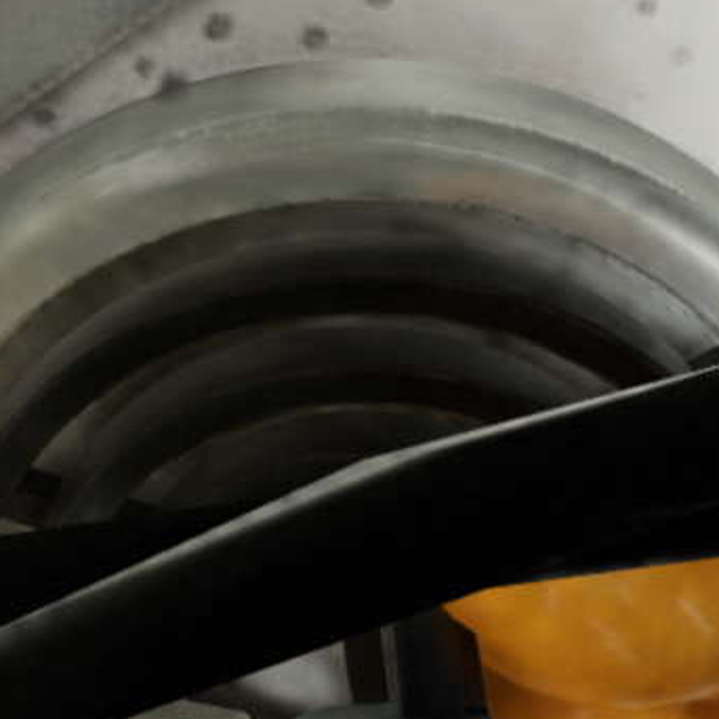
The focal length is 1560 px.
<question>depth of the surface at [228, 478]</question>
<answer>18.0 centimeters</answer>
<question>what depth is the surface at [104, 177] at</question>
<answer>16.7 centimeters</answer>
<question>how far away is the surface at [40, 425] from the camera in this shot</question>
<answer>17.4 centimeters</answer>
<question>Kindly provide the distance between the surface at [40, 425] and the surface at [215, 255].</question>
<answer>2.7 centimeters</answer>
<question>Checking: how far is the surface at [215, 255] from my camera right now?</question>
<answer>17.7 centimeters</answer>
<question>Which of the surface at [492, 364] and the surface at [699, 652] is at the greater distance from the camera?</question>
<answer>The surface at [492, 364]</answer>
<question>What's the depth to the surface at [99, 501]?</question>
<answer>17.9 centimeters</answer>
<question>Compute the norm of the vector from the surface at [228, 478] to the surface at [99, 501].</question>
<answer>1.5 centimeters</answer>
